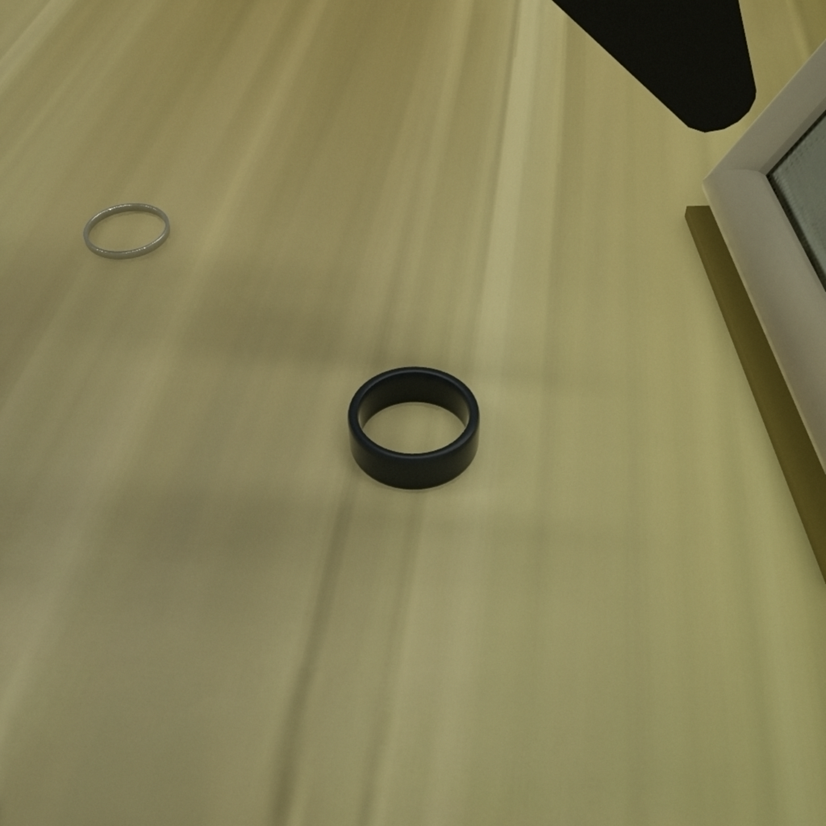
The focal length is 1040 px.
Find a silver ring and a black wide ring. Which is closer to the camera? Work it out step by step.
Silver ring: pixel (152, 246), depth ~ 22.6 cm
Black wide ring: pixel (403, 465), depth ~ 17.5 cm
Compare the depths: 17.5 < 22.6
Answer: black wide ring
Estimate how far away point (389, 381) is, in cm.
18.9
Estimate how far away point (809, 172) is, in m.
0.199
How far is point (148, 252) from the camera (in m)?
0.227
